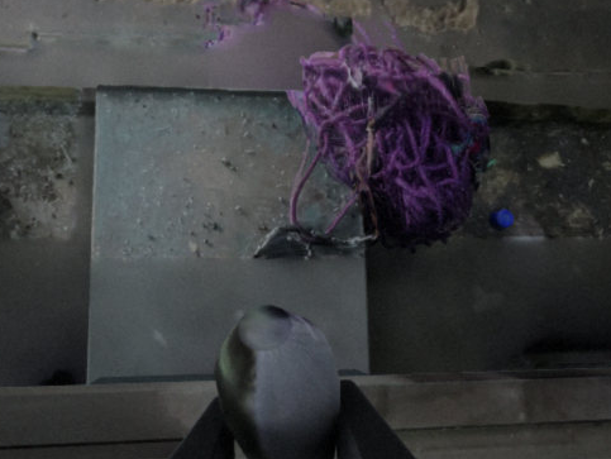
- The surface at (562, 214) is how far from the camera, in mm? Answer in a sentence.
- The surface at (562, 214) has a depth from the camera of 923 millimetres.
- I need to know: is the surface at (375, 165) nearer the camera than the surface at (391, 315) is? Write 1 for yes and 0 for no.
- 1
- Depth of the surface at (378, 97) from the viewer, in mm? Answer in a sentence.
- From where the picture was taken, the surface at (378, 97) is about 697 millimetres away.
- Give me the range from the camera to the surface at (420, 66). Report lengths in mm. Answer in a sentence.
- The depth of the surface at (420, 66) is 699 millimetres.
